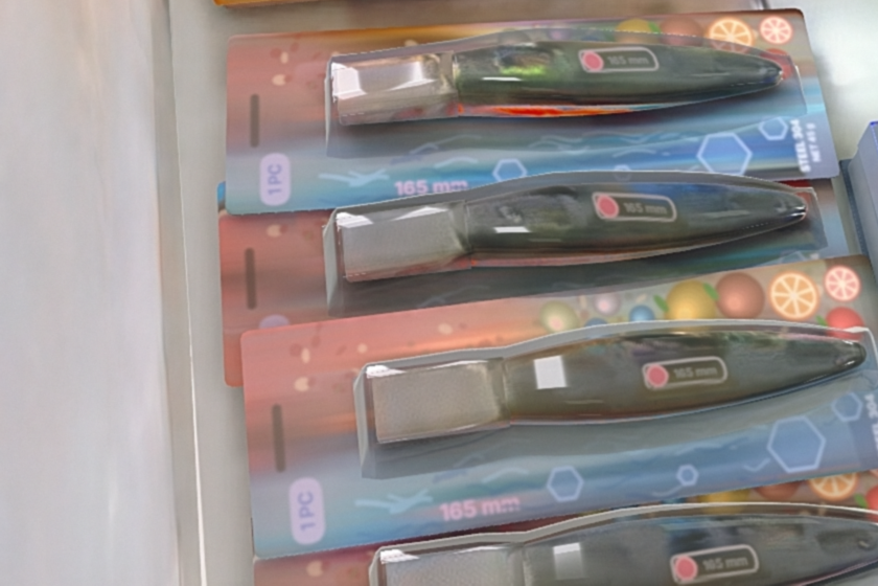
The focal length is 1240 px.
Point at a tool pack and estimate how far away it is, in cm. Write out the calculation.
Location: (332, 251)
Edge pixels: (220, 284), (797, 262)
Size in the image = √((797 − 220)² + (284 − 262)²) = 577 px
Actual size ≈ 19.9 cm
Distance from the camera = focal length × actual size / size in the image = 1240 × 19.9 / 577 = 42.8 cm
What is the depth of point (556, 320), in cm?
41.8
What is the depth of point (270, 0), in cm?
49.8
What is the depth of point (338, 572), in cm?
38.4
